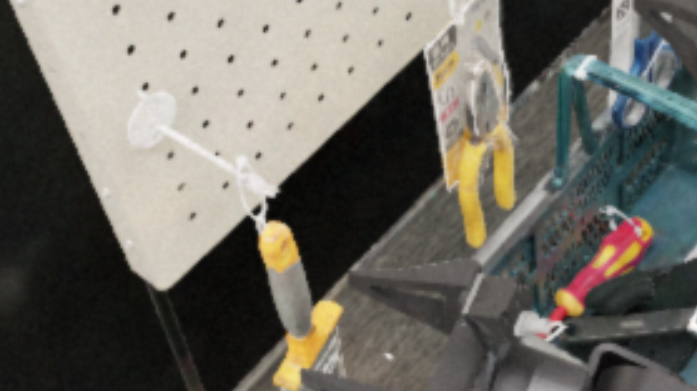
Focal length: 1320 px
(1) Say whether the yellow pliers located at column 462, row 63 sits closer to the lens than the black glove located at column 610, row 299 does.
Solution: yes
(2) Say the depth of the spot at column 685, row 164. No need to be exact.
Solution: approx. 113cm
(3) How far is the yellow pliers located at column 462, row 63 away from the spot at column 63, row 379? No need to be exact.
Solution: approx. 34cm
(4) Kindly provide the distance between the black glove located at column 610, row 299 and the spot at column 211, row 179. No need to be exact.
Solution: approx. 38cm
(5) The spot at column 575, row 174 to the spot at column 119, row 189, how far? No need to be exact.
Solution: approx. 40cm
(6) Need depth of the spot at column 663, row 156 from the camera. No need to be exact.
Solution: approx. 113cm
